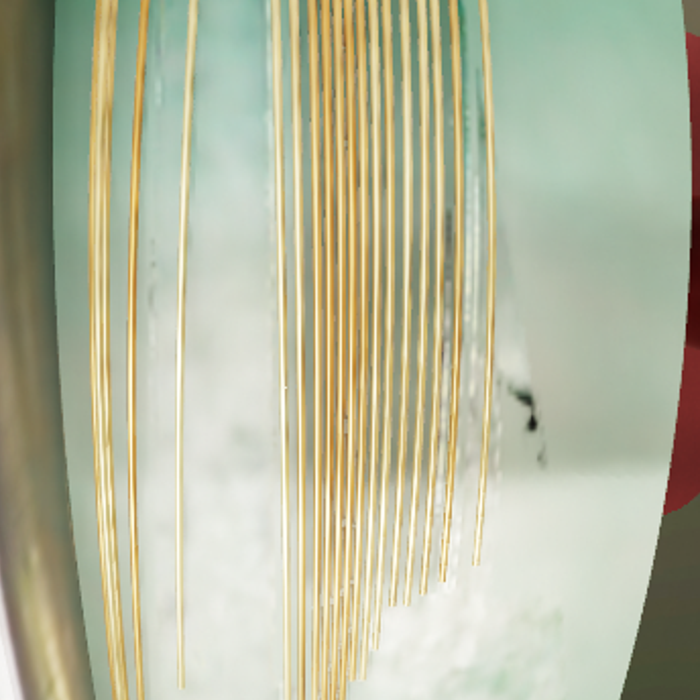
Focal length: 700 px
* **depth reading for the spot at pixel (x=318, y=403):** 19 cm
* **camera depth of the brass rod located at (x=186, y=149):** 17 cm
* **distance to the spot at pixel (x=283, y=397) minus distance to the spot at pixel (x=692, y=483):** -58 cm
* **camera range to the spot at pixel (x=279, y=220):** 18 cm
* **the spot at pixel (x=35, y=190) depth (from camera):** 16 cm
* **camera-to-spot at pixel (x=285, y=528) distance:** 19 cm
